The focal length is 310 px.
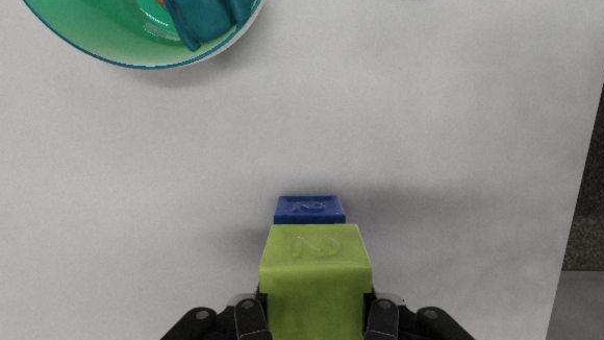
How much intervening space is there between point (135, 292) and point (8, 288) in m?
0.120

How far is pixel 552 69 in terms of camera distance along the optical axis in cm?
25.9

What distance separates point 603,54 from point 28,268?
1.784ft

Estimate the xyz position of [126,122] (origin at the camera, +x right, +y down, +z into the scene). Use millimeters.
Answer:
(-149, -40, 270)

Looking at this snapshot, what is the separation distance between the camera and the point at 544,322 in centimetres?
31.0

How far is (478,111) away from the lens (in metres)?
0.266

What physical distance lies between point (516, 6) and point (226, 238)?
0.313 metres

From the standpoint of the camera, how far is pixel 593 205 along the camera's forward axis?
3.102ft

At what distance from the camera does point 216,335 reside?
0.422 ft

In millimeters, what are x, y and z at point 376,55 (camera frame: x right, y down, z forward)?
(61, -93, 258)

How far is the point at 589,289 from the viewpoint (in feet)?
3.012

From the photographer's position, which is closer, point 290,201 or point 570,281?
point 290,201

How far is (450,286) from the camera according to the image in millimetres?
302

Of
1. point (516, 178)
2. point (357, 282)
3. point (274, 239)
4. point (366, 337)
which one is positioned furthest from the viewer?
point (516, 178)

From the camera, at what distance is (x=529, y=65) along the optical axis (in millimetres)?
258

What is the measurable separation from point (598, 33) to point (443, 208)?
0.187 meters

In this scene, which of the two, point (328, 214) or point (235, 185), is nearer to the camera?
point (328, 214)

